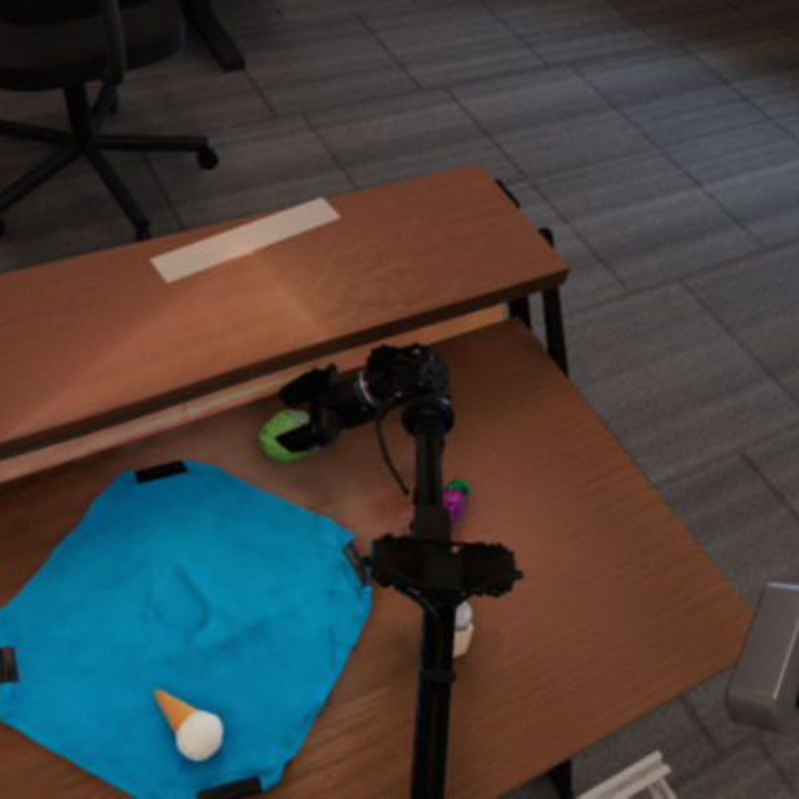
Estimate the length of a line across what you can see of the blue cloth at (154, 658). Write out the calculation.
Actual span ≈ 29.7 cm
Opposite edges: (92, 773), (250, 484)
Span in the image = √((250 − 92)² + (773 − 484)²) = 329 px
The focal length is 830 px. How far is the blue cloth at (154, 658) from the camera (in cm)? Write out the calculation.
Distance = focal length × actual span / span in the image = 830 × 29.7 / 329 = 74.9 cm
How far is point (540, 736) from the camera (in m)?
0.740
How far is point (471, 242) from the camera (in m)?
0.943
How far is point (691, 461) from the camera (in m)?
1.863
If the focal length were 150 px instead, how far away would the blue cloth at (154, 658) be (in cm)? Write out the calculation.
Distance = focal length × actual span / span in the image = 150 × 29.7 / 329 = 13.5 cm
